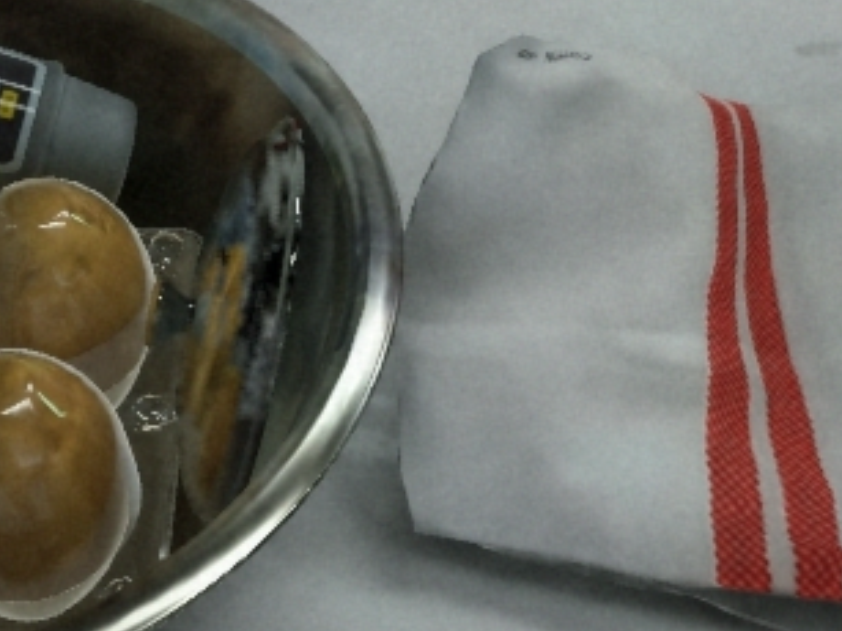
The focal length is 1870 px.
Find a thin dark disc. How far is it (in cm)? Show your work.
Position in the image: (267, 204)
Edge pixels: (187, 498), (244, 153)
Apparent span = sqrt((244 - 187)**2 + (498 - 153)**2) = 350 px
Actual span ~ 7.0 cm
Depth = focal length * actual span / apparent span = 1870 * 7.0 / 350 = 37.4 cm
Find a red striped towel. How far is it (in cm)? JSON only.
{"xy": [815, 399], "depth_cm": 40.4}
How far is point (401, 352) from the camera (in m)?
0.391
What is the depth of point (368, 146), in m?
0.383
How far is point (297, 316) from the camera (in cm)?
40.0
